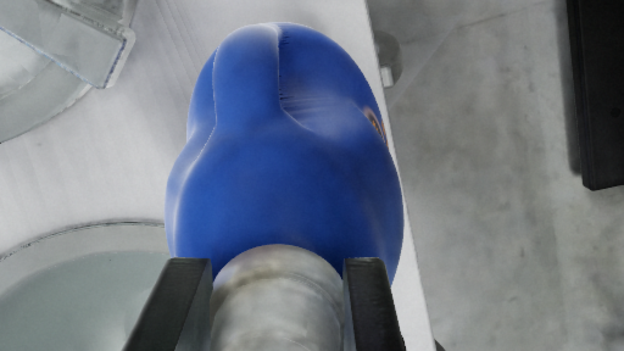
point-to-point distance the blue detergent bottle seen at (x=290, y=131)–the spot at (x=312, y=65):
50 mm.
camera range to the blue detergent bottle seen at (x=290, y=131):
126 mm.
distant one of the spot at (x=361, y=206), the spot at (x=312, y=65):
The spot at (x=312, y=65).
